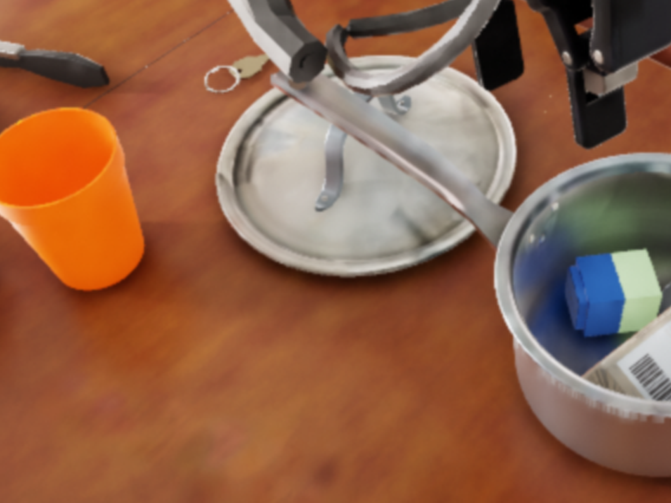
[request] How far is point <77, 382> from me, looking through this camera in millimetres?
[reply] 578 millimetres
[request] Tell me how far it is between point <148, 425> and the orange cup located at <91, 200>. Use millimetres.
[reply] 128 millimetres
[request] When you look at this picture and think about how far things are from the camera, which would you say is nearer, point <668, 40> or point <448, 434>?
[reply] Point <668, 40>
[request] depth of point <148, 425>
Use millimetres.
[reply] 552 millimetres
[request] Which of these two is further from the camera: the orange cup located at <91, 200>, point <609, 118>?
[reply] The orange cup located at <91, 200>
